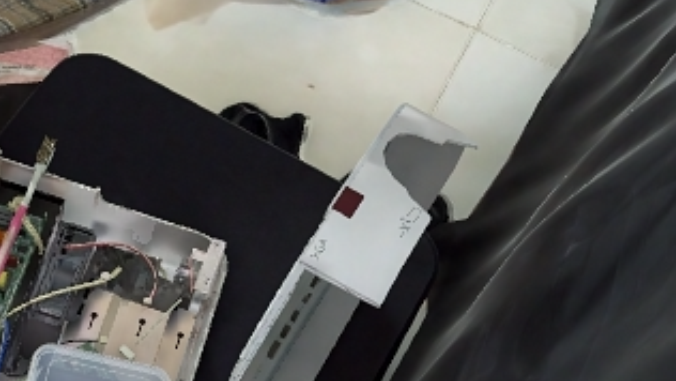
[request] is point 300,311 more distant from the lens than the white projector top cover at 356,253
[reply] Yes.
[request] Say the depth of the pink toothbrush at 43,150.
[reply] The pink toothbrush at 43,150 has a depth from the camera of 1.37 meters.
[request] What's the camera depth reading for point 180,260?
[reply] From the lens, point 180,260 is about 1.41 meters away.
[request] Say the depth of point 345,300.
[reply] Point 345,300 sits 1.43 meters from the camera.
